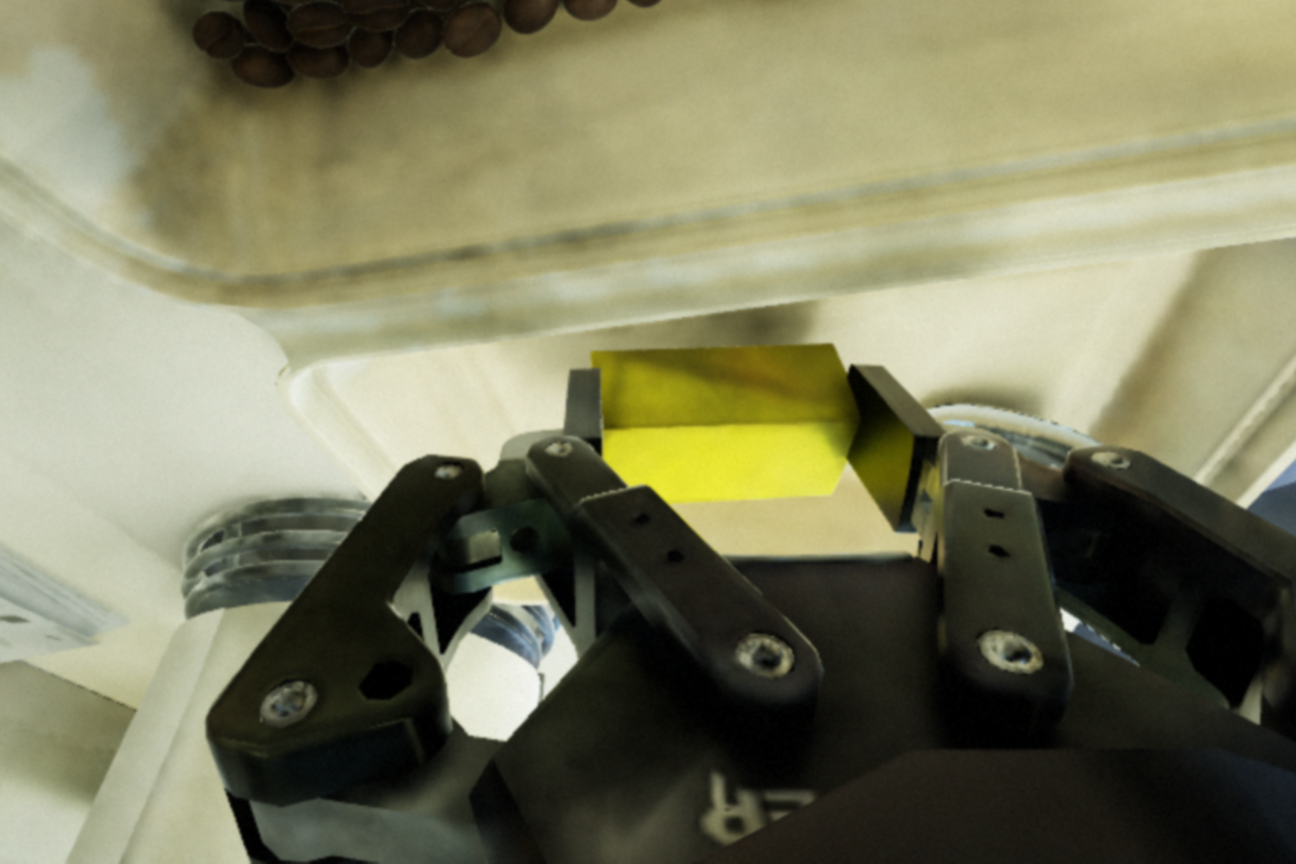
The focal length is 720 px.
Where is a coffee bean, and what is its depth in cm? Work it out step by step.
Pixel: (332, 66)
Endpoints: (287, 58), (350, 63)
Span in pixels = sqrt((350 - 287)^2 + (63 - 58)^2) = 63 px
True span: about 1.1 cm
Distance from the camera = focal length * true span / span in pixels = 720 * 1.1 / 63 = 12.6 cm
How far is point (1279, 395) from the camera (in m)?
0.16
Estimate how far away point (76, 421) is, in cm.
23.9
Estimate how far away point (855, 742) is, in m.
0.07
